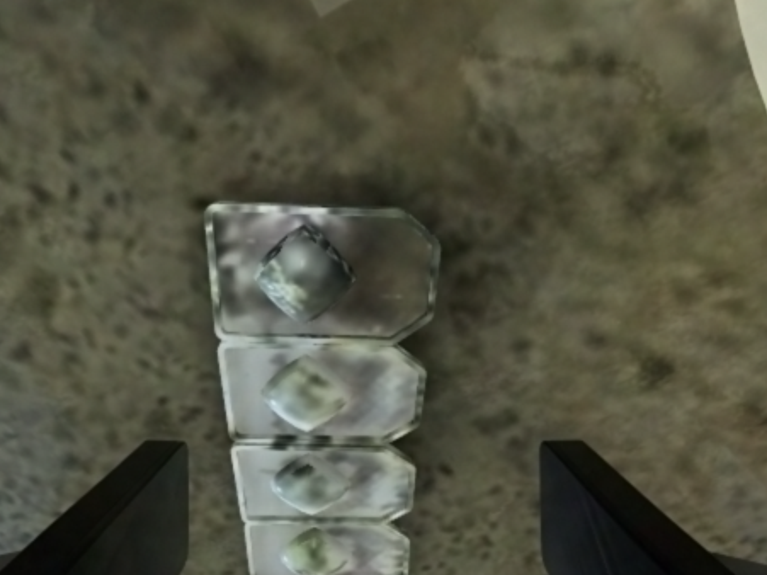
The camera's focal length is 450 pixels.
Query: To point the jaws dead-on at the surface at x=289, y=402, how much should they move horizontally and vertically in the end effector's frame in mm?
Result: left by 15 millimeters; up by 11 millimeters
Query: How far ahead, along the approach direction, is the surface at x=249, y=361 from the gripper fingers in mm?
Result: about 11 millimeters
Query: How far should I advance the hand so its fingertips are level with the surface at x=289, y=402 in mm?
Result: about 10 millimeters
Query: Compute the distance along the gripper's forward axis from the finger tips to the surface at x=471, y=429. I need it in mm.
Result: about 26 millimeters
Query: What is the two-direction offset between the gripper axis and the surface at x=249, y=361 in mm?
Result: left by 24 millimeters; up by 19 millimeters
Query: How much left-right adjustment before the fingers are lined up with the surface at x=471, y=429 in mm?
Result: right by 26 millimeters
